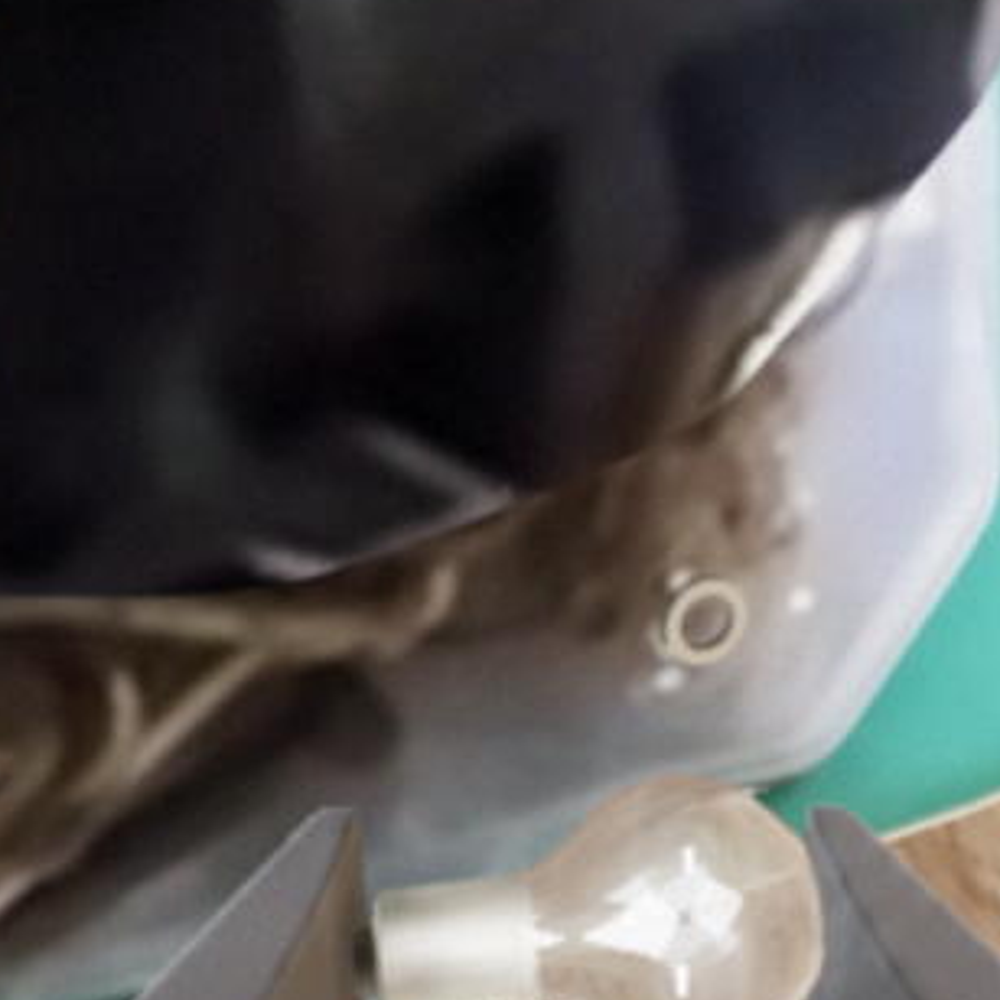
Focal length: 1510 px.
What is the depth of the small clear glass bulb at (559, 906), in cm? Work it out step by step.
Physical size ≈ 2.8 cm
Endpoints: (414, 886), (820, 942)
Size in the image = √((820 - 414)² + (942 - 886)²) = 410 px
Depth = focal length × physical size / size in the image = 1510 × 2.8 / 410 = 10.3 cm
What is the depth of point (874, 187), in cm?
9.7
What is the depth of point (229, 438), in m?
0.083
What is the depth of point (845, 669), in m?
0.156
